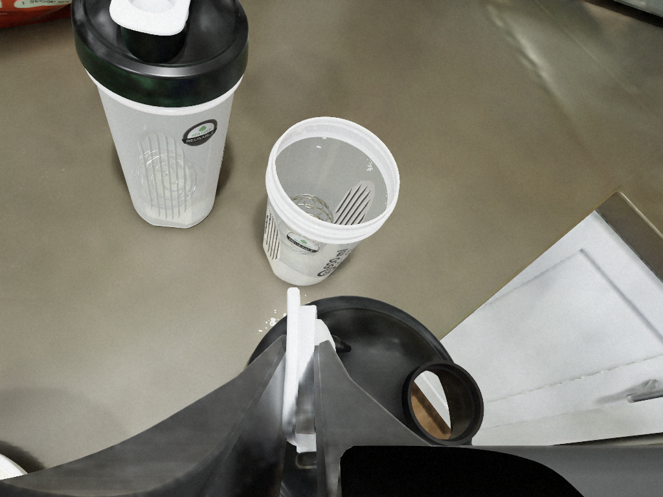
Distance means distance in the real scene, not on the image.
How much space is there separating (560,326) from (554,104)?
0.358 m

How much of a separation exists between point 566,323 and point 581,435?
0.881 feet

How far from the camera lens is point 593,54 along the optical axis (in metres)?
0.696

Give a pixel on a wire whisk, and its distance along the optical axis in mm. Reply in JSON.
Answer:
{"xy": [324, 204], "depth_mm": 423}

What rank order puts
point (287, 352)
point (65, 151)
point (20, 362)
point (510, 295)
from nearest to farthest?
point (287, 352), point (20, 362), point (65, 151), point (510, 295)

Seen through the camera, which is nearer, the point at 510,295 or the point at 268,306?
the point at 268,306

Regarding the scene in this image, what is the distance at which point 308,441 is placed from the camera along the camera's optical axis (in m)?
0.140

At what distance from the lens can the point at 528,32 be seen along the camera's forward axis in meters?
0.679

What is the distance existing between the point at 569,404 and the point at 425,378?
0.409m

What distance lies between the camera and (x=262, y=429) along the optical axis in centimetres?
8.3

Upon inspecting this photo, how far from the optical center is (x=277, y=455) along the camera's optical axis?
103 mm

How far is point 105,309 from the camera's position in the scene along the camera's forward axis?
384mm

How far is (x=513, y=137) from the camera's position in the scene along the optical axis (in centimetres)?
58.2

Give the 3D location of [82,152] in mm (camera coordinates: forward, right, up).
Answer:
(436, -221, 86)

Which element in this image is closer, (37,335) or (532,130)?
(37,335)

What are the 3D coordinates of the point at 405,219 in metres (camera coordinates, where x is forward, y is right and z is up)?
(0.493, 0.075, 0.029)

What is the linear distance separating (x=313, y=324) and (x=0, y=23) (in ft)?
1.704

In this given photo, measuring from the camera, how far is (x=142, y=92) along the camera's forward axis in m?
0.259
